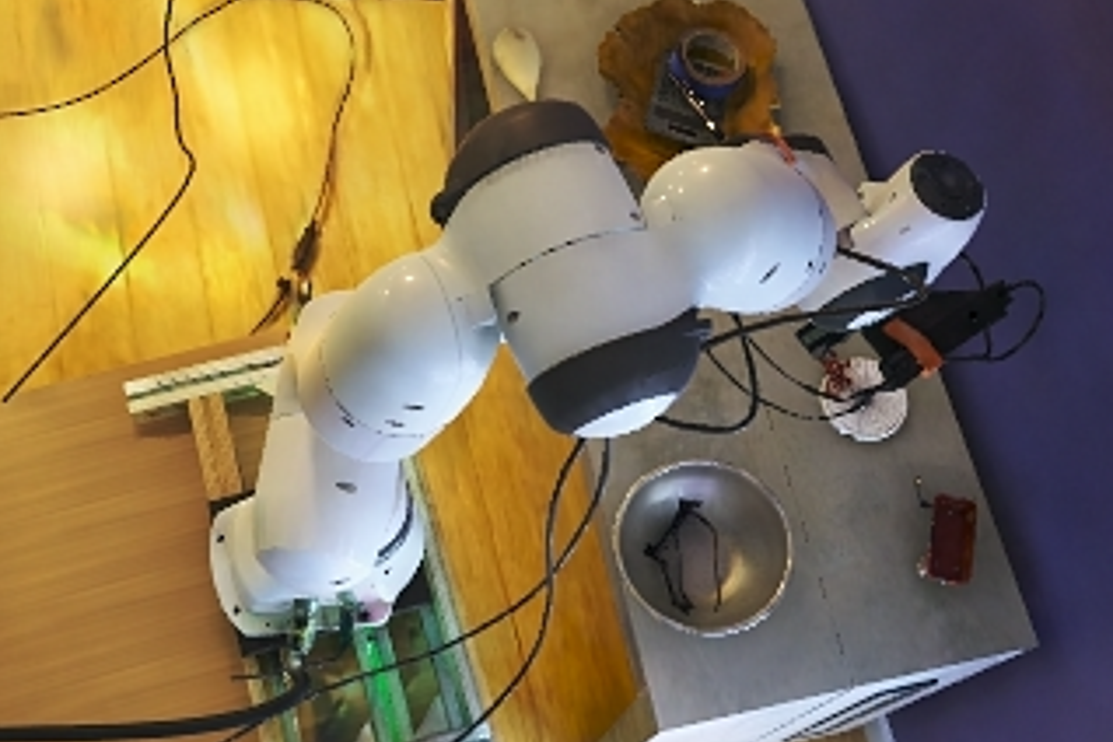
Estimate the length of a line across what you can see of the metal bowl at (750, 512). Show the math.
Real size ≈ 19.8 cm
Edge pixels: (613, 547), (794, 547)
Apparent size = 794 - 613 = 181 px
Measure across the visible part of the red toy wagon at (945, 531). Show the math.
Real size ≈ 10.1 cm
Edge pixels: (945, 493), (945, 581)
Apparent size = 581 - 493 = 88 px
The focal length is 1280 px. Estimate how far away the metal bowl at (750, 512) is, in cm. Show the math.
Distance from the camera = focal length × real size / apparent size = 1280 × 19.8 / 181 = 140.0 cm
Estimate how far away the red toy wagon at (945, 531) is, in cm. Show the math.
Distance from the camera = focal length × real size / apparent size = 1280 × 10.1 / 88 = 146.9 cm
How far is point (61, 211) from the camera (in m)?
2.433
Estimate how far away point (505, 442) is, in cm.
230.2
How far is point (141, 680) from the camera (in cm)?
135.7
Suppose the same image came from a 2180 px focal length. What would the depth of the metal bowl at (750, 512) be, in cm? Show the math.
Distance from the camera = focal length × real size / apparent size = 2180 × 19.8 / 181 = 238.5 cm
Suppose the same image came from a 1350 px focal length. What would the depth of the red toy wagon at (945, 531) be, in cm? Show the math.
Distance from the camera = focal length × real size / apparent size = 1350 × 10.1 / 88 = 154.9 cm
